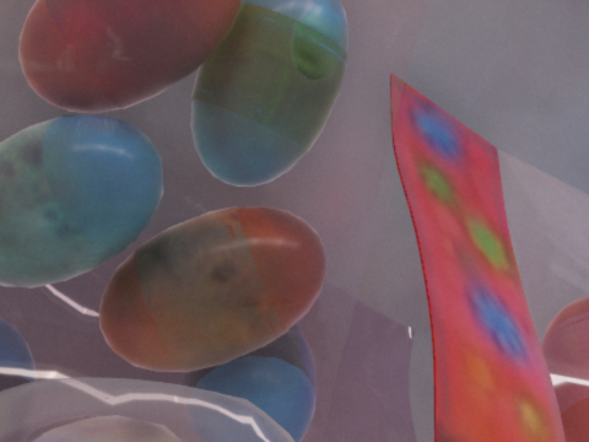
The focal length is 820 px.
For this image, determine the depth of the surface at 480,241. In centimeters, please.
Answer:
16.9
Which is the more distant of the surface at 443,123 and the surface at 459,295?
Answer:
surface at 443,123
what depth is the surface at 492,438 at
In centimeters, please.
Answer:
13.7
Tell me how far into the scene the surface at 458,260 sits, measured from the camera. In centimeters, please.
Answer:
15.8
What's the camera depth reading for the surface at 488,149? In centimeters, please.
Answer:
18.9
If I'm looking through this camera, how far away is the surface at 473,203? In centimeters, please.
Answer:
17.6
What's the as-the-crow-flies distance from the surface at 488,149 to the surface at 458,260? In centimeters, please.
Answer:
4.1
